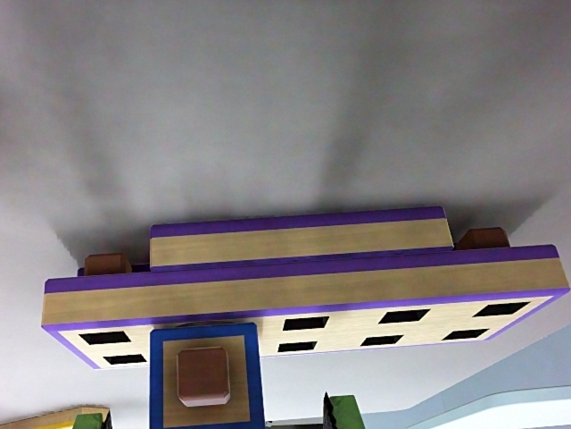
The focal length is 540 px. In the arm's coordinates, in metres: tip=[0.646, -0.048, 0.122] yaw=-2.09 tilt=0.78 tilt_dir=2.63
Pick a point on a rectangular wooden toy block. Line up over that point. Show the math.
Rectangular wooden toy block: at (296, 232)
Spot straight below the gripper: (214, 327)
Error right in the picture: about 0.028 m
Error up in the picture: about 0.004 m
Picture right, in the arm's axes = (cos(yaw), sin(yaw)) = (cos(-2.09), sin(-2.09)) = (-0.496, -0.868)
Picture up, in the arm's axes = (-sin(yaw), cos(yaw)) = (0.868, -0.496)
Move = error right * picture right + error up * picture up = 0.028 * (-0.496, -0.868) + 0.004 * (0.868, -0.496) = (-0.010, -0.026) m
Target = tip + move = (0.646, -0.048) + (-0.010, -0.026) = (0.636, -0.074) m
Length of the move = sqrt((-0.010)^2 + (-0.026)^2) = 0.028 m
Lined up before moving (within 0.02 m)? 0.028 >= 0.02, so no
